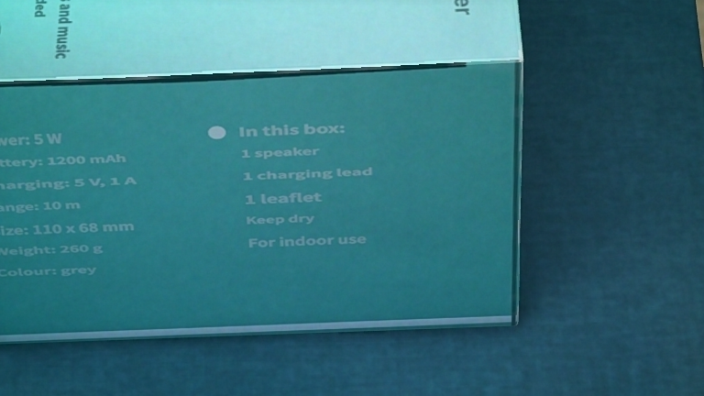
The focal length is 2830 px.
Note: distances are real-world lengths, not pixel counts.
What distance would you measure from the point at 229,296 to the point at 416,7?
0.098 m

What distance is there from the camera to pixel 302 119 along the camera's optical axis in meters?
0.720

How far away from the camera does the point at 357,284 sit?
0.763 metres

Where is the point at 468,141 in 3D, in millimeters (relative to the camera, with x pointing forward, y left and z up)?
(728, -30, 14)

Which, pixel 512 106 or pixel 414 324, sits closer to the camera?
pixel 512 106

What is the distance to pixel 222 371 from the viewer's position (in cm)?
76.6

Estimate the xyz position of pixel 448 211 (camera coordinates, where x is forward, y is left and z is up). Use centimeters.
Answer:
(74.5, -2.5, -0.3)

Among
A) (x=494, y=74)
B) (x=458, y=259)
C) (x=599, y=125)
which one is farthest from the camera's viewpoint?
(x=599, y=125)

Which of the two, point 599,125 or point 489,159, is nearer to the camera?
point 489,159

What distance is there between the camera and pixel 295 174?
733 mm

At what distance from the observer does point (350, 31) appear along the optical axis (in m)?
0.718

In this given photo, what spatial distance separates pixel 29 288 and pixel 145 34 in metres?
0.084

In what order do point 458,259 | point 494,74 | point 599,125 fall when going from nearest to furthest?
point 494,74 < point 458,259 < point 599,125

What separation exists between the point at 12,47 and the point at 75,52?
1.6 centimetres

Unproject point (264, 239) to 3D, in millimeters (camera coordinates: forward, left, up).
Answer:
(749, 23, -11)

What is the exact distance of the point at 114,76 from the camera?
27.86 inches

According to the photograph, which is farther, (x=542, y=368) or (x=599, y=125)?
(x=599, y=125)

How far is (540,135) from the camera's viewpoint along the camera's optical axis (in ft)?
2.738

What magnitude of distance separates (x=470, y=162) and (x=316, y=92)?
0.156ft

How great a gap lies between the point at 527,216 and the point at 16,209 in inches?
6.10

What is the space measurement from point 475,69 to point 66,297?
0.133 metres

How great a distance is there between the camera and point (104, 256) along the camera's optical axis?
75.1 cm

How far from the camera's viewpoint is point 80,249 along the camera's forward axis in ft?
2.458
